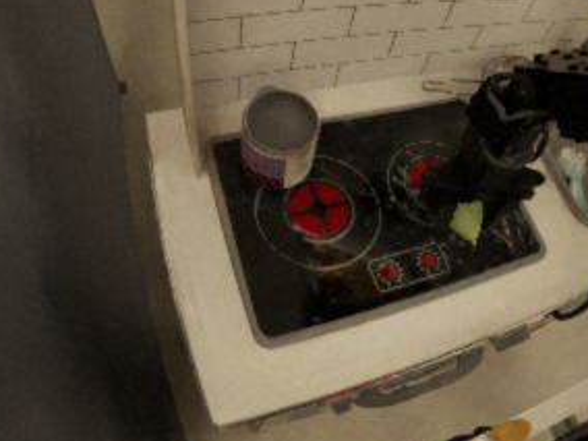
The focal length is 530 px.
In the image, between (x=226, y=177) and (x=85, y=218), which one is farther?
(x=85, y=218)

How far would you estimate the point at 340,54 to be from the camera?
0.472 meters

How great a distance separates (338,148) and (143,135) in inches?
35.12

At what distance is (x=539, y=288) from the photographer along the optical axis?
438mm

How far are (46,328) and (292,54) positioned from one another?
0.355 metres

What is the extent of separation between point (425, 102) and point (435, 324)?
22.8cm

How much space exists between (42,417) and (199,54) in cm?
33.5

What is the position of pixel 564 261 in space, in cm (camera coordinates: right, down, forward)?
(25.2, 4.5, 45.2)

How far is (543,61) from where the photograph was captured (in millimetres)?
253

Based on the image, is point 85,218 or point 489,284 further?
point 85,218

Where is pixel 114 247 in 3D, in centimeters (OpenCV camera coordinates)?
(-31.7, 5.3, 89.8)

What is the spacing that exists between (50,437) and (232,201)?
0.266 m

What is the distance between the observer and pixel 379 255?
1.437 feet

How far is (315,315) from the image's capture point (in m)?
0.412

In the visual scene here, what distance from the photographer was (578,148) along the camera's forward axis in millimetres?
598

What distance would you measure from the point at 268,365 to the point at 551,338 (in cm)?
96.3

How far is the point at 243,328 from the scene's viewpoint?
40.8 cm

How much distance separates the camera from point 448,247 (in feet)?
1.463

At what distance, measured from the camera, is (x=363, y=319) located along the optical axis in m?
0.414

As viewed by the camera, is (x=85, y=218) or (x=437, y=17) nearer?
(x=437, y=17)

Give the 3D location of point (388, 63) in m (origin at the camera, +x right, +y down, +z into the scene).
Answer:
(0.091, -0.157, 0.501)
